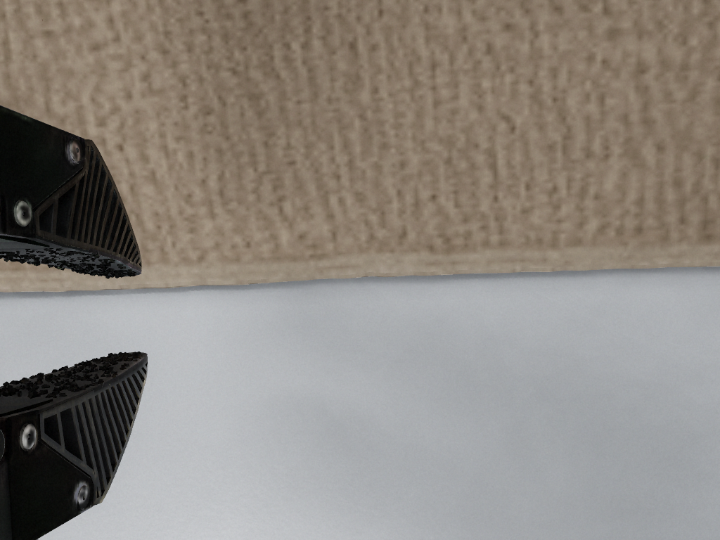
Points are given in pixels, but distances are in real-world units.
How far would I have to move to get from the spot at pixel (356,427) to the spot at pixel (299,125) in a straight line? roughly 12 centimetres
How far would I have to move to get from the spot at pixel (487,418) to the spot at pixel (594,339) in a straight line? roughly 5 centimetres
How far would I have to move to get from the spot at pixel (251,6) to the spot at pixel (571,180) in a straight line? roughly 12 centimetres
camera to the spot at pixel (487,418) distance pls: roughly 25 centimetres
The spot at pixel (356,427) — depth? roughly 26 centimetres
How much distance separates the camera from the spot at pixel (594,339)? roughly 24 centimetres
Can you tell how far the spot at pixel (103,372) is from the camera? roughly 17 centimetres
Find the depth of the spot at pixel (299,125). roughly 23 centimetres
